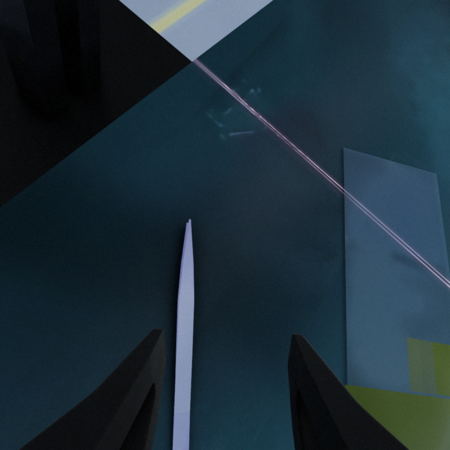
* **nearer jaws pixel (206, 401) vs pixel (372, 116):** pixel (206, 401)
* **lens-to-pointed strip distance (cm):** 17.2
* **the pointed strip height off gripper centerline, wrist view (cm; count down as positive):** 9.1
* **gripper advance to level with pixel (206, 360) (cm):** 5.5
* **TCP lateral offset to the pointed strip (cm; count left as positive):** 2.3
* **Tool tip up/down in camera frame to pixel (206, 360):** down
